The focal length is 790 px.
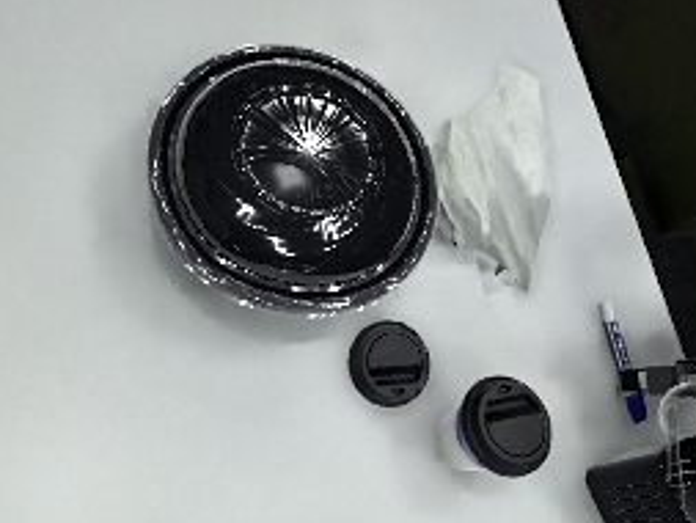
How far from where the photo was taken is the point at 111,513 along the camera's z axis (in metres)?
0.632

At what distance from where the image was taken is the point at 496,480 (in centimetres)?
74.6

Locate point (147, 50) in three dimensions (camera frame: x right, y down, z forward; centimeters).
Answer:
(-20.5, -21.5, 78.7)

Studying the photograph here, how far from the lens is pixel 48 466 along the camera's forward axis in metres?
0.629

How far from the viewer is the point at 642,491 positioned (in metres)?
0.701

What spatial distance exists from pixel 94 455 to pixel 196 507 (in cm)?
9.2

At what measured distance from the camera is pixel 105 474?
0.640 meters

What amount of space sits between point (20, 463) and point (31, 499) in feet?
0.093

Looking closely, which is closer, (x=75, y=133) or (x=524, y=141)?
(x=75, y=133)

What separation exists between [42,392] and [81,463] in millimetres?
65

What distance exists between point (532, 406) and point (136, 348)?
1.109 feet

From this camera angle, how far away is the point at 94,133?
0.738 meters

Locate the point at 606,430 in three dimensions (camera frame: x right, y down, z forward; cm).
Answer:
(25.7, 16.6, 80.3)

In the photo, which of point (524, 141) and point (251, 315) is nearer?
point (251, 315)

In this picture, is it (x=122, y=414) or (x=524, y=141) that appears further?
(x=524, y=141)

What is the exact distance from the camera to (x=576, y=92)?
3.149 feet

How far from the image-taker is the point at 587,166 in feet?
3.023

